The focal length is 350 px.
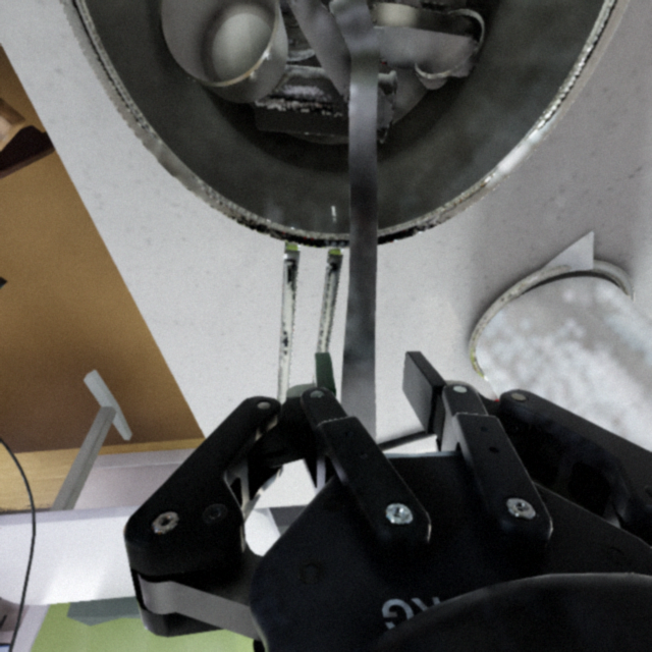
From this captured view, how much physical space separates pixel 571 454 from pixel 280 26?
192mm

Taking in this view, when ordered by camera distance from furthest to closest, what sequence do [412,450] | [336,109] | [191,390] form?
1. [412,450]
2. [191,390]
3. [336,109]

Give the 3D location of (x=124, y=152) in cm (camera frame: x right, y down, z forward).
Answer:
(-12.8, -11.0, 22.5)

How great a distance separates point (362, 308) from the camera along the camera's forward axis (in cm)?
16.5

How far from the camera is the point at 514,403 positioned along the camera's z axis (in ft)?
0.390

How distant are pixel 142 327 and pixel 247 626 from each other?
1615 millimetres

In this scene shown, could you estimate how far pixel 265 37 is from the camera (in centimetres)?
17.0

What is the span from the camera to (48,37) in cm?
18.8

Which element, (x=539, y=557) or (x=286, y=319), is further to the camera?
(x=286, y=319)

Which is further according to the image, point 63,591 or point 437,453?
point 63,591

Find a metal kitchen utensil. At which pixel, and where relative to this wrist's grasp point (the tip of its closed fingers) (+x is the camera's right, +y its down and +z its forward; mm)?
(364,292), offset (-2, -37, -9)

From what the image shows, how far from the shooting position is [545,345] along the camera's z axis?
267 mm

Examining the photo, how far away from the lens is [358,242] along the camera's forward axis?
0.512ft

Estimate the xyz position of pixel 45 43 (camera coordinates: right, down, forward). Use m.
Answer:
(-0.150, -0.151, 0.189)

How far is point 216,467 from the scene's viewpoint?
0.289 feet

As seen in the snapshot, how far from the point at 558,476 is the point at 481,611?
9.2 cm

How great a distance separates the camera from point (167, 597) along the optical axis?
0.234ft

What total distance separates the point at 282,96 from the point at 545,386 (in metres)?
0.253
